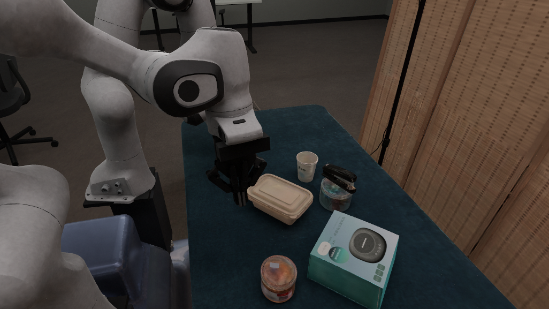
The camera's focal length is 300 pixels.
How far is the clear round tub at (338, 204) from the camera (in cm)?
89.1
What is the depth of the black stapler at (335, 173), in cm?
90.0
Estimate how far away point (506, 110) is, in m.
1.179
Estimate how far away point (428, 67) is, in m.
1.517
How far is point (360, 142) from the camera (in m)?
2.155
